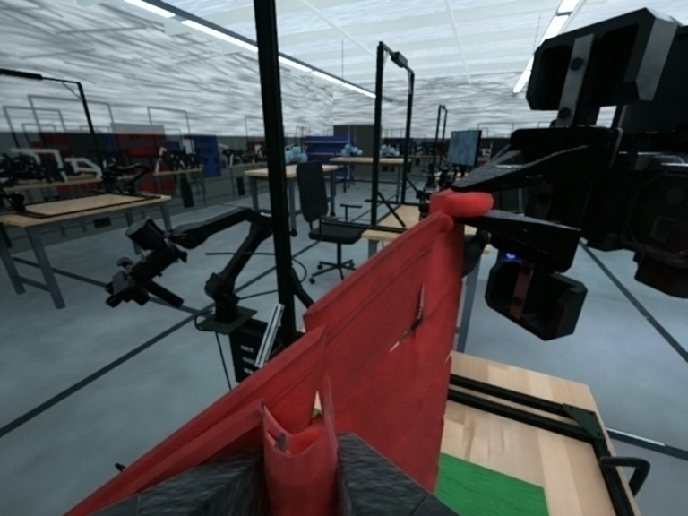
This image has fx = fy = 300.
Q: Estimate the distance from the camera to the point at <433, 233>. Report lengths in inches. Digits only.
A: 5.9
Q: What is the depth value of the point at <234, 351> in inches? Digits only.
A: 38.5
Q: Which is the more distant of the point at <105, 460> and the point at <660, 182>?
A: point at <105, 460>
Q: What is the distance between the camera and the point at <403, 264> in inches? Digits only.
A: 5.6
